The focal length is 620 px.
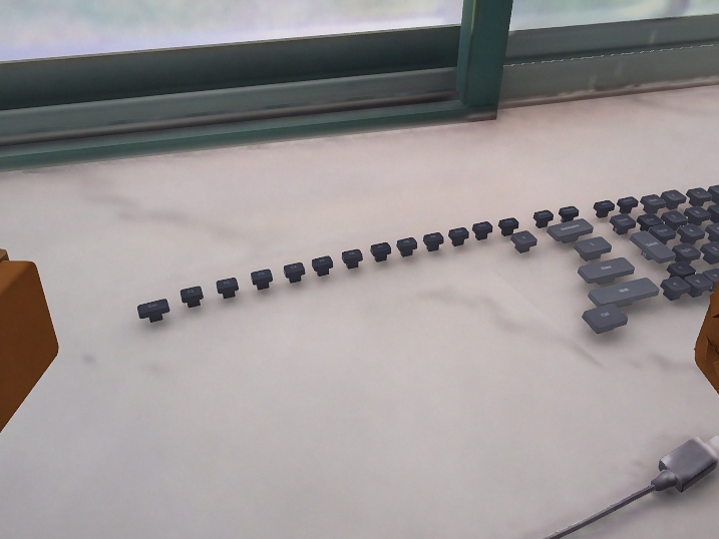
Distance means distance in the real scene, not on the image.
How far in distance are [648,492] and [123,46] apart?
23.10 inches

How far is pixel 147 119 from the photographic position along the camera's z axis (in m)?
0.628

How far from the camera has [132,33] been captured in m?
0.609

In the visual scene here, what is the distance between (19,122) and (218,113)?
18.8 cm

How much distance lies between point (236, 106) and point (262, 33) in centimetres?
7.9

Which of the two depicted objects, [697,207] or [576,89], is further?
[576,89]

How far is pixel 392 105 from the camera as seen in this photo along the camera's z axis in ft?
2.162

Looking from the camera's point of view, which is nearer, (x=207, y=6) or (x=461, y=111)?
(x=207, y=6)

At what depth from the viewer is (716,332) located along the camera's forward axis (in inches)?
2.62

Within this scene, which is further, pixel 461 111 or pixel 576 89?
pixel 576 89

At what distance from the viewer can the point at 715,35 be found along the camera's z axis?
719 mm

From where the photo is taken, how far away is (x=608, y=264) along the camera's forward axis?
0.454m

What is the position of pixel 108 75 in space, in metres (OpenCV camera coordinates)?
(-0.249, -0.193, 0.621)

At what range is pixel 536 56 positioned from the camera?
68.3 cm

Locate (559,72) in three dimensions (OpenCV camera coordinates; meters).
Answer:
(0.219, -0.216, 0.679)

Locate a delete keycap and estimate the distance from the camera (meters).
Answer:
(658, 248), 0.469 meters

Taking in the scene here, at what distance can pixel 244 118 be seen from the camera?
0.632 metres

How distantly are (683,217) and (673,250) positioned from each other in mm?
48
